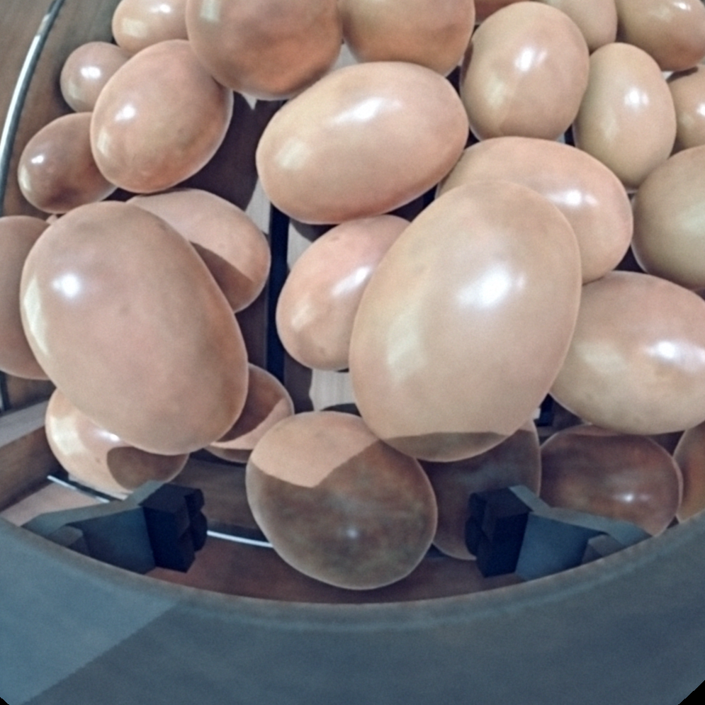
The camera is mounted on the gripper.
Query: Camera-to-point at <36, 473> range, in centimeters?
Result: Approximately 11.2 cm
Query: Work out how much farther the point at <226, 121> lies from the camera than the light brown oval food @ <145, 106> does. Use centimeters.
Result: Approximately 3.5 cm
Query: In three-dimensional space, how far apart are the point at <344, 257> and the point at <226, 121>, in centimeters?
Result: Approximately 8.1 cm
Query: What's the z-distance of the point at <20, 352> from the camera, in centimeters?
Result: Approximately 8.0 cm
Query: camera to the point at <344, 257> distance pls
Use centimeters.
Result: Approximately 11.4 cm
